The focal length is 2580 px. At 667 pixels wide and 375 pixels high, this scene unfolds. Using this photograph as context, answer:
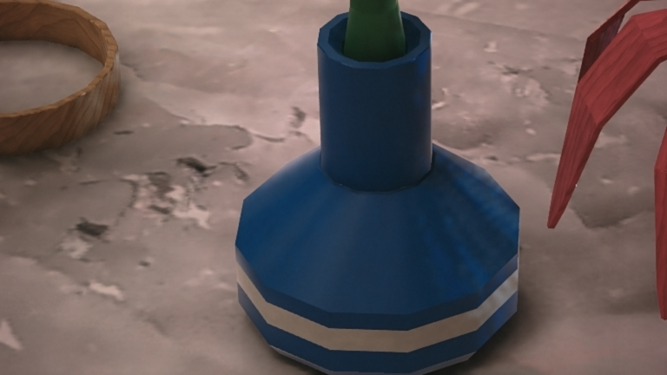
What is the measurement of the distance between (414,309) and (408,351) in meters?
0.01

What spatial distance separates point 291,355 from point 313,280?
1.16 inches

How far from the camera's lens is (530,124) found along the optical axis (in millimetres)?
864

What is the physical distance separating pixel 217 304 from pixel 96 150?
0.09m

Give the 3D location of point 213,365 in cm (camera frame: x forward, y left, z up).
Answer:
(76.6, 3.6, -5.3)

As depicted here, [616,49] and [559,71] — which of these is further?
[559,71]

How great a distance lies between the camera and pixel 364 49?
28.60 inches

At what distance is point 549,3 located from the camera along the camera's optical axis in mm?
925

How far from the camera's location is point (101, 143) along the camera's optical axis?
862 millimetres

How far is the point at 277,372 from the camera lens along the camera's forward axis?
76.3cm

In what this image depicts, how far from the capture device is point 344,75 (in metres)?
0.72

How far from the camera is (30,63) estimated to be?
2.962 ft

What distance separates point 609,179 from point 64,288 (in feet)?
0.59

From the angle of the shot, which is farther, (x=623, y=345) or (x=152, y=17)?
(x=152, y=17)

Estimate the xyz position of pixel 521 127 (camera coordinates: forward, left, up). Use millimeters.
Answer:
(863, -63, 20)

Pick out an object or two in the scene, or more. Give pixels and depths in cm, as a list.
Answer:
- ring (85,37): 90.1 cm
- vase (389,258): 74.1 cm
- lotus (646,42): 72.1 cm

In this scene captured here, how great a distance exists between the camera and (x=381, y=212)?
0.74 meters

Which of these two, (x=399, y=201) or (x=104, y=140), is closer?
(x=399, y=201)
